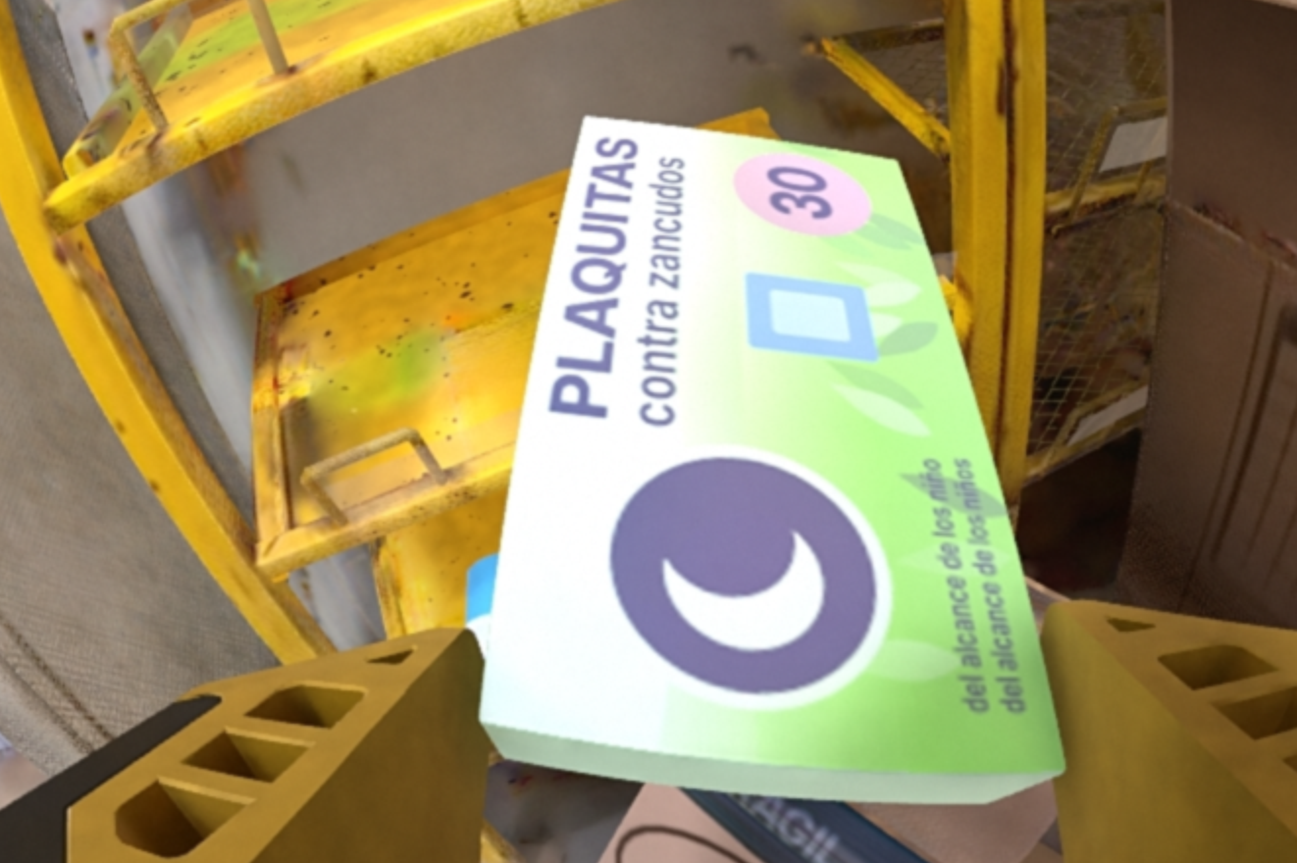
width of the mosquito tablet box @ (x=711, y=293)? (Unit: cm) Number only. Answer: 6.9
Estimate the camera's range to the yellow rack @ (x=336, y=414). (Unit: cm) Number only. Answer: 30.8
